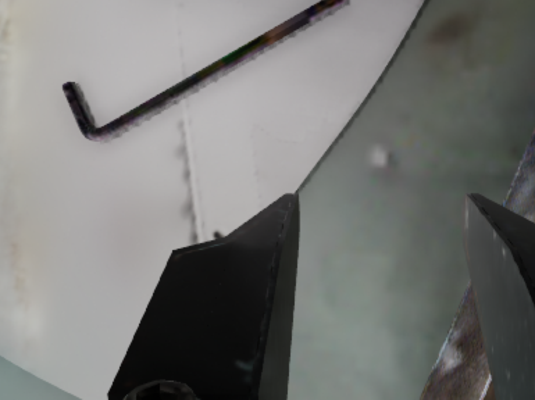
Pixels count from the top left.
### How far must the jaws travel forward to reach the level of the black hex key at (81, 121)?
0.171 m

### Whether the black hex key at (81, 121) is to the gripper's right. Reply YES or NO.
NO

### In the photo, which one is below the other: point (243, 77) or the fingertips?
the fingertips

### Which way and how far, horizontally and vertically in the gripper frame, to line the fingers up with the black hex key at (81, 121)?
0.103 m to the left and 0.038 m down

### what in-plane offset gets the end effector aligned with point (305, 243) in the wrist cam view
0.019 m to the left and 0.071 m down

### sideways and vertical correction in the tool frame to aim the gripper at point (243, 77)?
0.042 m to the left and 0.021 m down

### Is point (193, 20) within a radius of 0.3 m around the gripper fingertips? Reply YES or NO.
YES

